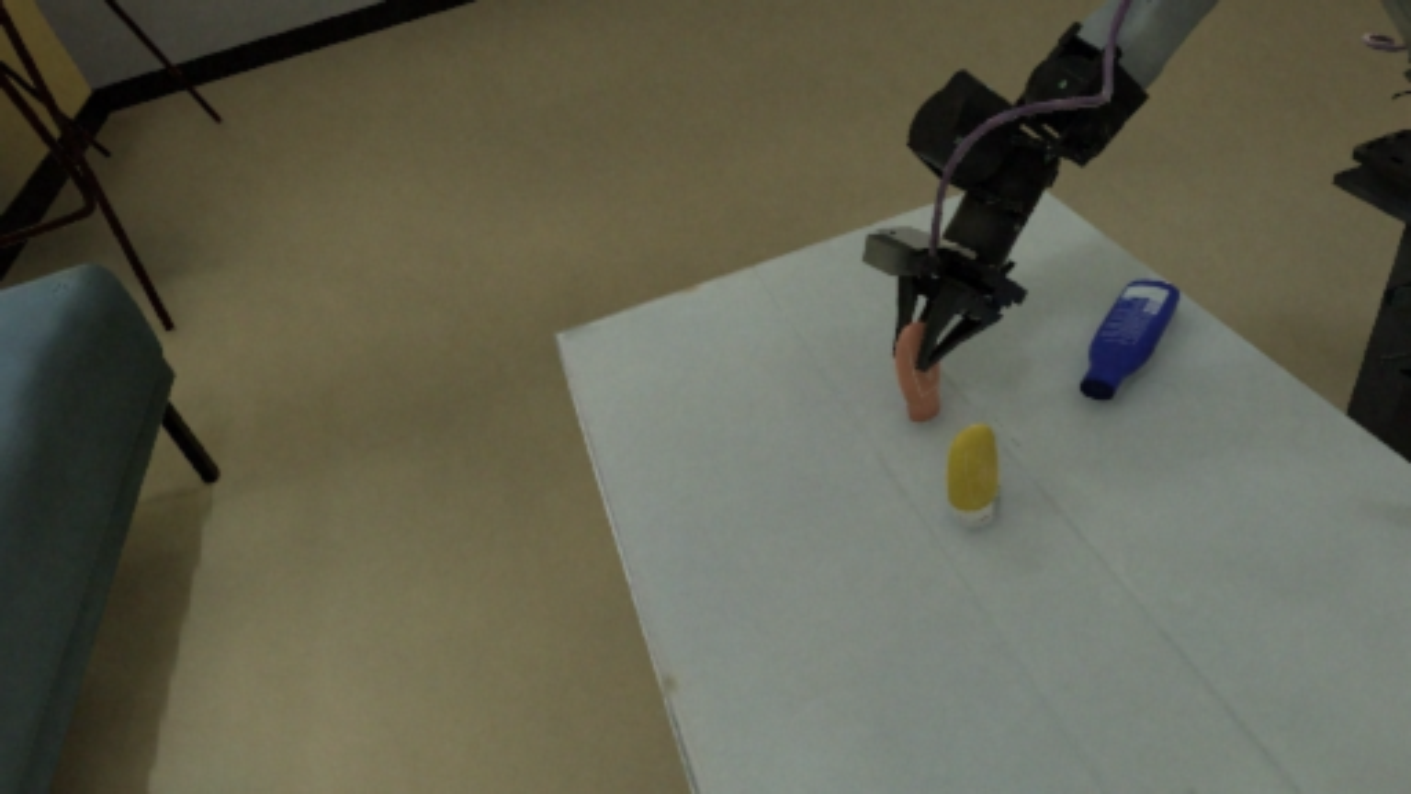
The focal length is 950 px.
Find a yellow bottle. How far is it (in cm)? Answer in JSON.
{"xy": [974, 508], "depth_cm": 74.8}
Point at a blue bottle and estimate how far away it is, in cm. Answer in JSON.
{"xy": [1117, 332], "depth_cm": 85.7}
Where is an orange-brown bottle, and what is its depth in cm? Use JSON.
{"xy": [910, 379], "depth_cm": 82.8}
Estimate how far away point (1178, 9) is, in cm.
71.6
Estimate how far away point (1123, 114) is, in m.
0.733
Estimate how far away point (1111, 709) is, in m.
0.631
